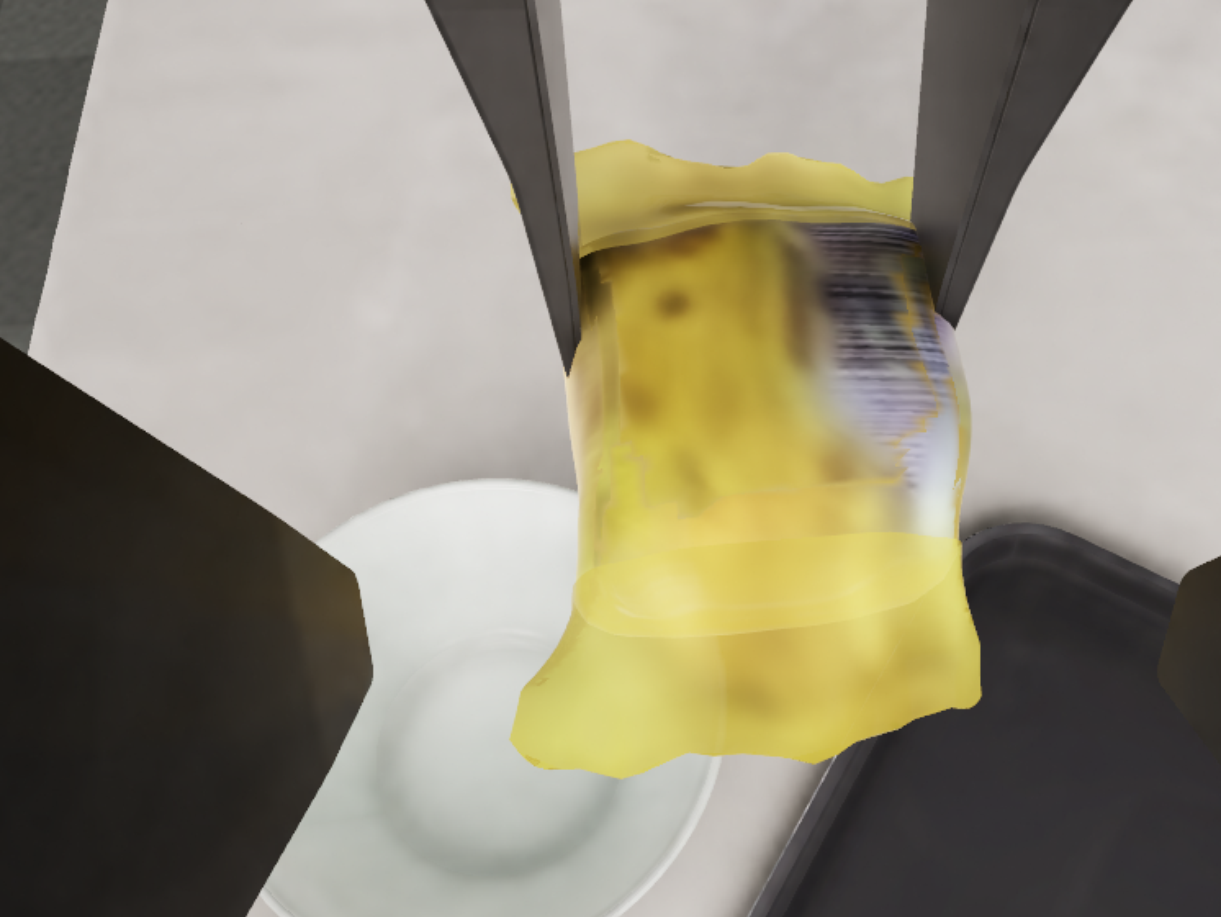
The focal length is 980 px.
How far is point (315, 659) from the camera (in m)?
0.078
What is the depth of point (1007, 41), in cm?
12.9
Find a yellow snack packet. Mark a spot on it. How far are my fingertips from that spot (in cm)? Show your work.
Where the fingertips would meet: at (767, 620), depth ≈ 9.1 cm
Yellow snack packet: at (770, 341), depth ≈ 15.1 cm
Ahead = object depth - fingertip depth = 15.1 - 9.1 = 6.0 cm
Right of the fingertips ≈ 0.6 cm
Down from the fingertips ≈ -3.9 cm
Straight-line distance = sqrt(ahead^2 + right^2 + down^2) = sqrt(6.0^2 + 0.6^2 + (-3.9)^2) = 7.2 cm
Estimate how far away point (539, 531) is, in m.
0.257
